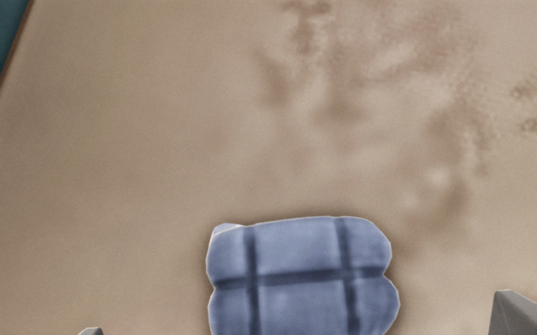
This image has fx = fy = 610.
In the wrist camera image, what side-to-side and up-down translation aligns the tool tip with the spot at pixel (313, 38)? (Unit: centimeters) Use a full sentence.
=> You point straight at the spot at pixel (313, 38) after moving 1.4 centimeters to the right and 2.3 centimeters up.
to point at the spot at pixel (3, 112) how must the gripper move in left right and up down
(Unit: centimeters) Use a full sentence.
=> The end effector points straight at the spot at pixel (3, 112) after shifting 8.6 centimeters to the left and 0.5 centimeters up.
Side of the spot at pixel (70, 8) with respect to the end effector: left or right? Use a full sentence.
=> To bring the tool in line with the spot at pixel (70, 8), nudge it left.
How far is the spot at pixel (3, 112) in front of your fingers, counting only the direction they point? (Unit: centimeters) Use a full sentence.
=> In the gripper's forward direction, the gap from the tips to the spot at pixel (3, 112) measures 9.6 centimeters.
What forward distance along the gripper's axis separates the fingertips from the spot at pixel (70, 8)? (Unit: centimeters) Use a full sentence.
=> Only counting the approach direction, the spot at pixel (70, 8) is forward of the fingertip plane by 12.6 centimeters.
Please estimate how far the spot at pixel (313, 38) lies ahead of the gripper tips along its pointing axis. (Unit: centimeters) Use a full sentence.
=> The forward offset of the spot at pixel (313, 38) from the gripper's fingertips along the gripper's pointing direction is 11.2 centimeters.
